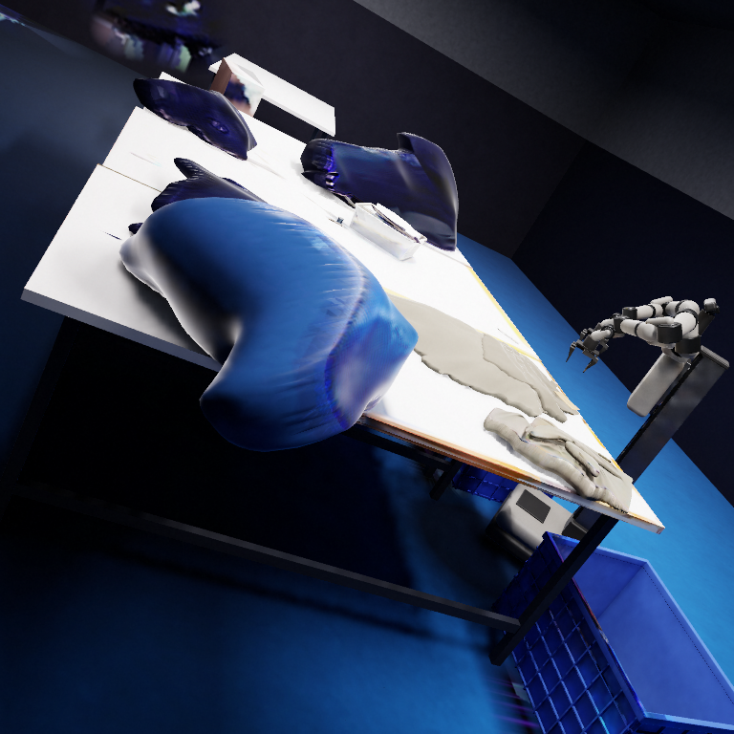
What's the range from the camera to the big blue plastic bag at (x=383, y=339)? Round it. 1.9 metres.
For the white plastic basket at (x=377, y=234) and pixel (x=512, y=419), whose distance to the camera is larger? The white plastic basket at (x=377, y=234).
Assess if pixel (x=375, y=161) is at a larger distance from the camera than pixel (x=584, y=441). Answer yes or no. Yes.
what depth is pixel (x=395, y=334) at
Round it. 1.9 metres.
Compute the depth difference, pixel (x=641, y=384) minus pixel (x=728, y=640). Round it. -0.7 metres.
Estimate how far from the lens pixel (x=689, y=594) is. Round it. 4.1 metres.
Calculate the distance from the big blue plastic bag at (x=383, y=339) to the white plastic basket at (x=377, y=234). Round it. 1.9 metres.
